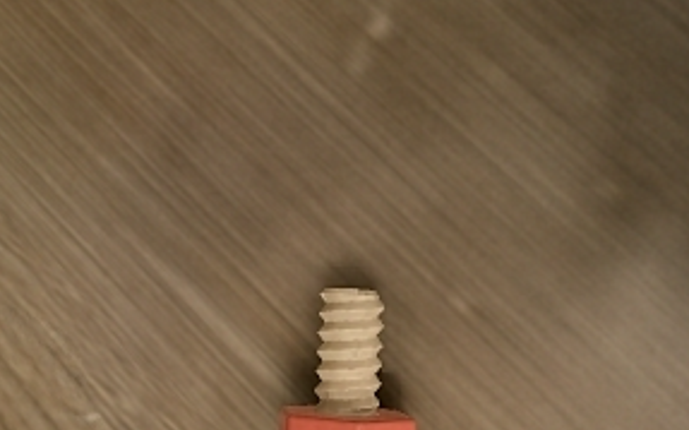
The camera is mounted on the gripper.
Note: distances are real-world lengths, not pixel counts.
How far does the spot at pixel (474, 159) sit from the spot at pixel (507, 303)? 1.1in
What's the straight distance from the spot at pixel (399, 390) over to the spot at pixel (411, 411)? 0.2in
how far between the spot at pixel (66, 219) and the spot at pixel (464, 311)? 3.7in
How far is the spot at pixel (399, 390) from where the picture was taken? 6.7in
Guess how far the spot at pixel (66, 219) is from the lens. 7.6in
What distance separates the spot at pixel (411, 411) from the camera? 6.7in
